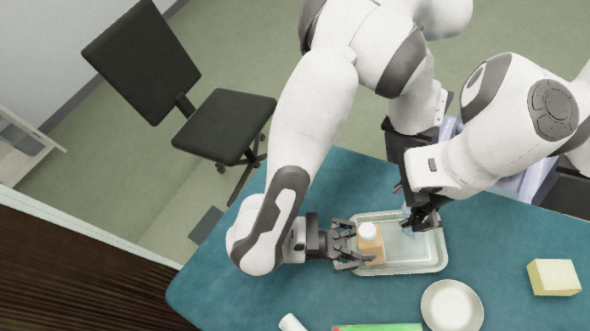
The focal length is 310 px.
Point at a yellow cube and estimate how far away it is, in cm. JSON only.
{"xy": [554, 279], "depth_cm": 64.2}
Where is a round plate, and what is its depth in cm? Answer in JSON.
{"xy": [451, 303], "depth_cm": 71.8}
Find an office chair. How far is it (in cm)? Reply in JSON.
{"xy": [137, 44], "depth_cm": 142.3}
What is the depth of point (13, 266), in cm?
84.8
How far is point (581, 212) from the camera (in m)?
0.888
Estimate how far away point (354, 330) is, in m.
0.681
